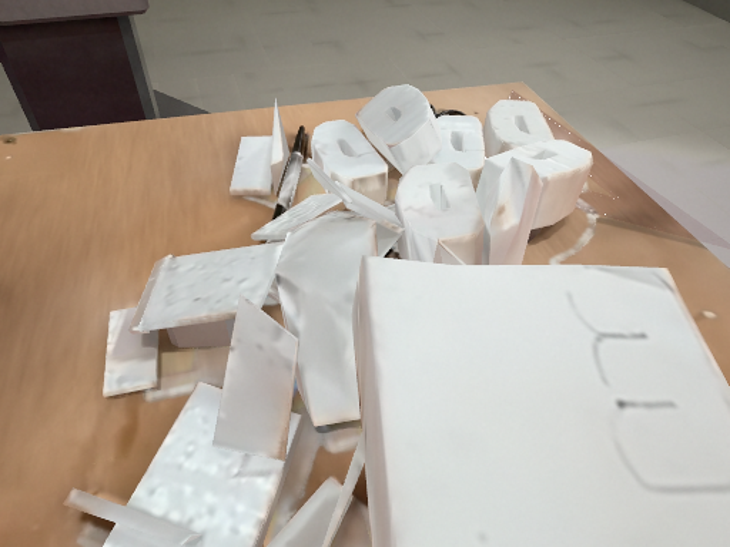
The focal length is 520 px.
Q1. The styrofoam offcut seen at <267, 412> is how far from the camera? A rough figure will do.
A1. 20cm.

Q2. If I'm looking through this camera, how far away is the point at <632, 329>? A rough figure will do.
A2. 16cm.

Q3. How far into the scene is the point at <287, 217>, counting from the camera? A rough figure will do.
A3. 29cm.

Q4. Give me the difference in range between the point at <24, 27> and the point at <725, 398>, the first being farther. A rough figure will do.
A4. 33cm.

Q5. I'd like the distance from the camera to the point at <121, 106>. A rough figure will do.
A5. 55cm.

